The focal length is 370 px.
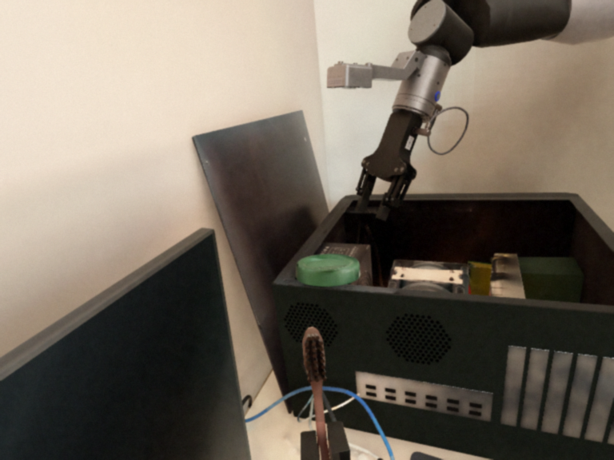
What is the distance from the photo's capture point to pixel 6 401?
141 millimetres

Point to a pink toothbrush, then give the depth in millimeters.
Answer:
(312, 367), 179 millimeters

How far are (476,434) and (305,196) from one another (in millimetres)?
444

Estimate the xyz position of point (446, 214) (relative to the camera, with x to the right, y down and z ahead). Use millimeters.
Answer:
(258, -29, 689)

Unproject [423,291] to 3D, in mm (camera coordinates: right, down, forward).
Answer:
(126, 67, 404)

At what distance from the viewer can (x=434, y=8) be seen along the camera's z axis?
19.42 inches

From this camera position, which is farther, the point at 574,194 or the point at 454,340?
the point at 574,194

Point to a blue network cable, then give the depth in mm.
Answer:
(381, 432), 433 mm

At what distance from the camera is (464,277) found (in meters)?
0.492

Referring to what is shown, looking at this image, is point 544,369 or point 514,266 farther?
point 514,266

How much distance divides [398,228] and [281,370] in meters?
0.355

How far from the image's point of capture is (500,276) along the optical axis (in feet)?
1.672

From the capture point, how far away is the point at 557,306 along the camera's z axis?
1.165ft

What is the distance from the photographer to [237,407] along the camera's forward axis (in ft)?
1.015

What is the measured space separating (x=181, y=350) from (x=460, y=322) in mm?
288

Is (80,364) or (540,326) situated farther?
(540,326)

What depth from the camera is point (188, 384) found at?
24.4 centimetres

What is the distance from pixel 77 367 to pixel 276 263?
40.2 centimetres

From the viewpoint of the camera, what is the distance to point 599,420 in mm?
383
